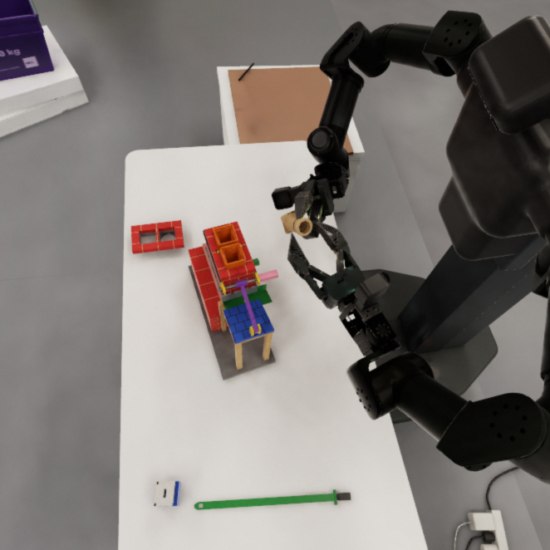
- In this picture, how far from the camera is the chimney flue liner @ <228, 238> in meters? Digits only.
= 0.905
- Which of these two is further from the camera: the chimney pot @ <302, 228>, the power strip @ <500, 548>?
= power strip
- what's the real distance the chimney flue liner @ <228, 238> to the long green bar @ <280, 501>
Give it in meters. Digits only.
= 0.555
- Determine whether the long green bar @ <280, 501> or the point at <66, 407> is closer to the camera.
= long green bar @ <280, 501>
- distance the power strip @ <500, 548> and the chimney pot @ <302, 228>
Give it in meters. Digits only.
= 1.433
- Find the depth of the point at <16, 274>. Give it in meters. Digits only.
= 1.976
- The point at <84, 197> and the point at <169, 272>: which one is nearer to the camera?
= point at <169, 272>
